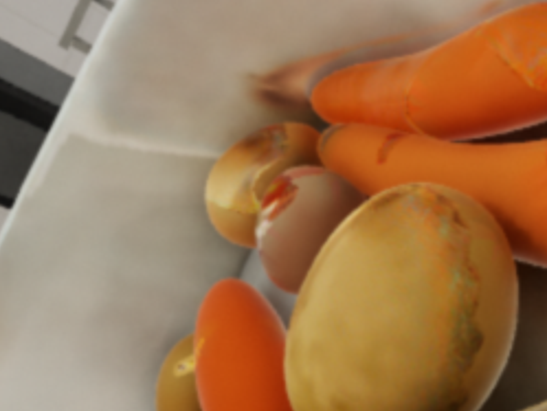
the long orange carrot at (411, 93) distance from lens: 13 centimetres
depth to point (132, 278): 21 centimetres
point (211, 295) observed depth: 18 centimetres
point (392, 280) camera range: 7 centimetres
point (227, 247) camera distance: 22 centimetres
viewer distance to the brown potato at (383, 363): 7 centimetres
